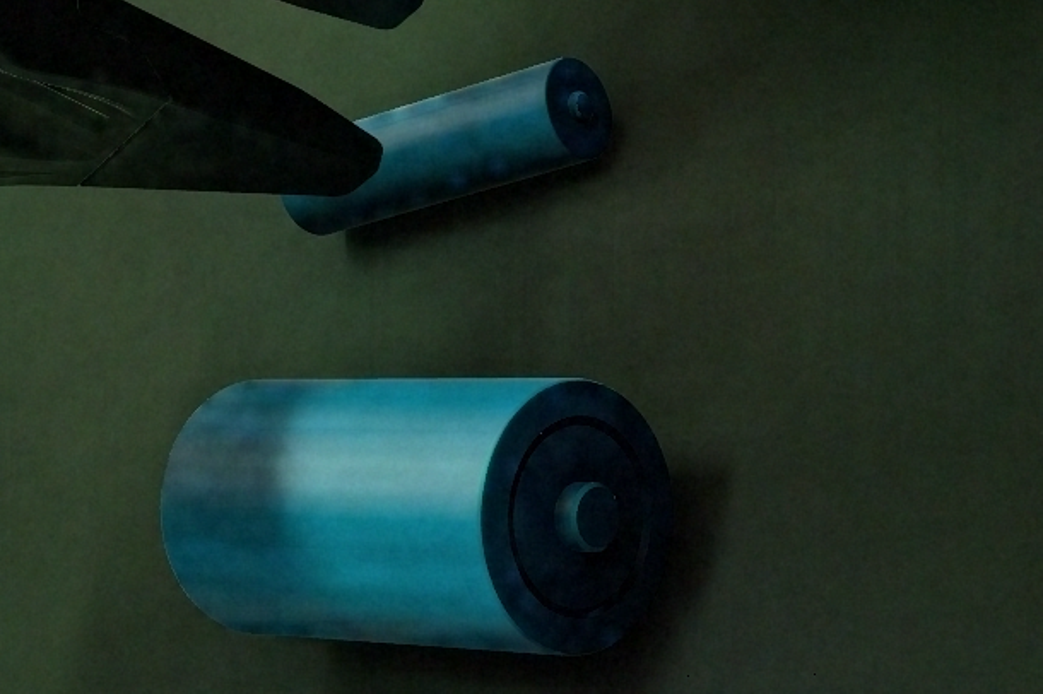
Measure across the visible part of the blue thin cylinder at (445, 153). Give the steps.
Physical size: about 1.4 cm
Opposite edges: (429, 97), (459, 198)
Size in the image = sqrt((459 - 429)^2 + (198 - 97)^2) = 105 px
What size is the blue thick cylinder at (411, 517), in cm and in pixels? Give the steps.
Physical size: about 6.6 cm
Opposite edges: (160, 517), (673, 517)
Size in the image = 673 - 160 = 513 px
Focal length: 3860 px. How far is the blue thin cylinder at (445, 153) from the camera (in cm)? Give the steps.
Distance = focal length * physical size / size in the image = 3860 * 1.4 / 105 = 51.5 cm
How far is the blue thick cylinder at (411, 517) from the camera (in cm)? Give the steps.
Distance = focal length * physical size / size in the image = 3860 * 6.6 / 513 = 49.7 cm
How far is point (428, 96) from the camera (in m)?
0.551
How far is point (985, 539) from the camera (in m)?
0.431
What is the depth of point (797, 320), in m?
0.472
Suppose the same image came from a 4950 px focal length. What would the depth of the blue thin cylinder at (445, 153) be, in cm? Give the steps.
Distance = focal length * physical size / size in the image = 4950 * 1.4 / 105 = 66.0 cm
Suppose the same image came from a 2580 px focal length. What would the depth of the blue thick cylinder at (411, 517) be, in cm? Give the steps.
Distance = focal length * physical size / size in the image = 2580 * 6.6 / 513 = 33.2 cm
